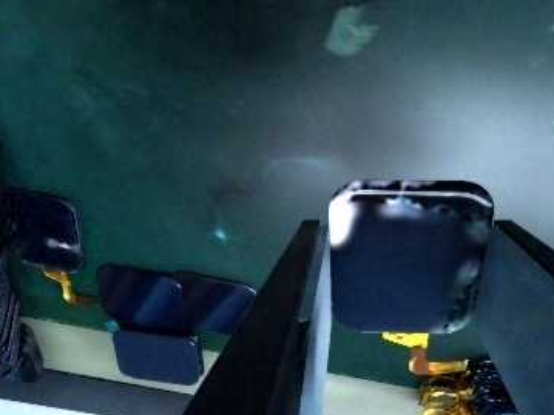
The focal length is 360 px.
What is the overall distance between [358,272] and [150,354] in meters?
0.173

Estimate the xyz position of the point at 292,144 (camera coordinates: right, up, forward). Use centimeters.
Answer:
(1.0, 2.7, 15.4)

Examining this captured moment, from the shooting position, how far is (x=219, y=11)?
0.137 meters

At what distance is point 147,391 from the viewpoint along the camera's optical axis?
0.876 feet

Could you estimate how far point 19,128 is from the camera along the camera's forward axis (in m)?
0.186

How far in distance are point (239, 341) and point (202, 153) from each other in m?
0.128

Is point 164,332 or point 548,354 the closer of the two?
point 548,354

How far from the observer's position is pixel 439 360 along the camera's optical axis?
0.189m

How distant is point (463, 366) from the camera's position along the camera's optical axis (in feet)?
0.339

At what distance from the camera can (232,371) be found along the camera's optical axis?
0.144 ft

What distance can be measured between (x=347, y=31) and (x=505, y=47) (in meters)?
0.058

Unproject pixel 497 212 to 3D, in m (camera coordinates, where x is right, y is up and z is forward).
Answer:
(0.099, -0.002, 0.142)

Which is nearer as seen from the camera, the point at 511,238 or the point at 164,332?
the point at 511,238

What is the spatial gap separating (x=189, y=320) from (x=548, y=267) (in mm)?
189

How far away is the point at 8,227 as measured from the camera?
0.216m

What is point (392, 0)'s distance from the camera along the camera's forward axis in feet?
0.386

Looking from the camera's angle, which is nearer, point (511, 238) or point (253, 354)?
point (253, 354)
